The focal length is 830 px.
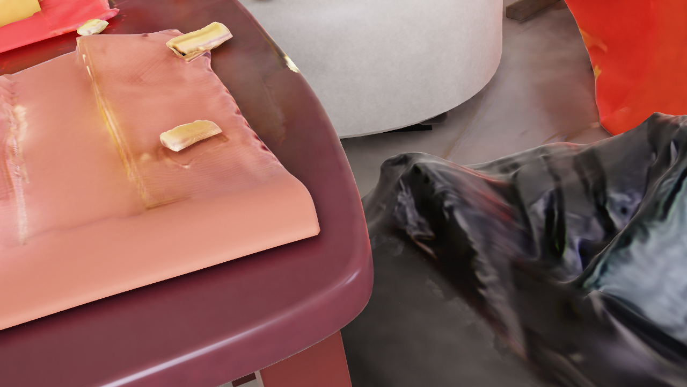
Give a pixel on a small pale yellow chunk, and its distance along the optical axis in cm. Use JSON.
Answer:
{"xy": [88, 29], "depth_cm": 52.9}

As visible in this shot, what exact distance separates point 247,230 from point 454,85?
828mm

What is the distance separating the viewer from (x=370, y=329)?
2.018ft

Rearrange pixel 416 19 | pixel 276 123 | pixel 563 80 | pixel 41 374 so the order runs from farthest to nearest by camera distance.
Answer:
1. pixel 563 80
2. pixel 416 19
3. pixel 276 123
4. pixel 41 374

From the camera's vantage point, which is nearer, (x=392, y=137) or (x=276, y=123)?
(x=276, y=123)

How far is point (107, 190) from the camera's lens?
1.200 ft

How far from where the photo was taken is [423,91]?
1083mm

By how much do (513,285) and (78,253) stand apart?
0.372 meters

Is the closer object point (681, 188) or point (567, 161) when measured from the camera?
point (681, 188)

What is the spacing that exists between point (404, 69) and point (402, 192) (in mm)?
377

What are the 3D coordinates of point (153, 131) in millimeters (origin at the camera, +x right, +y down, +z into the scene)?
(-91, -30, 400)

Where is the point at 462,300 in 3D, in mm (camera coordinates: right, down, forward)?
(88, 78, 611)

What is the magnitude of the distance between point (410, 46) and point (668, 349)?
1.890 feet

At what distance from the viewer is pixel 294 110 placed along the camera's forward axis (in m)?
0.402

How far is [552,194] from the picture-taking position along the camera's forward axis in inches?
27.71

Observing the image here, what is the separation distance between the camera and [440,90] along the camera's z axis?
109.5 centimetres

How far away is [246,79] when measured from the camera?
1.446 feet

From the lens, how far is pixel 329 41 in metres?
1.030

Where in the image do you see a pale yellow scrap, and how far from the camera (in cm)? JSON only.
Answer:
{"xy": [204, 40], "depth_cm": 47.6}
